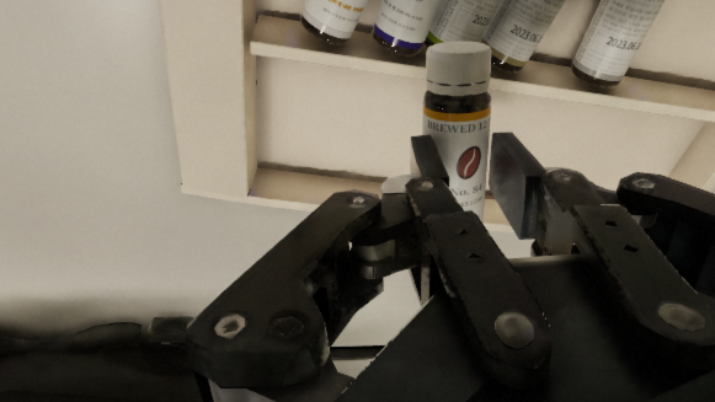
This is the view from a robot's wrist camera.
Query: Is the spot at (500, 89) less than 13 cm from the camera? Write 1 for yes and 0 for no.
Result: 0
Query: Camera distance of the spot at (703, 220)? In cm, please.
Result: 10.4 cm
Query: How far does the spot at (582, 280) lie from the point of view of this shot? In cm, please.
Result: 9.1 cm
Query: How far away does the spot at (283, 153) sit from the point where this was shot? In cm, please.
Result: 26.9 cm
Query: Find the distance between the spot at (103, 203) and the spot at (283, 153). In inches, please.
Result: 4.7 in
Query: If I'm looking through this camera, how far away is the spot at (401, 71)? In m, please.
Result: 0.211 m
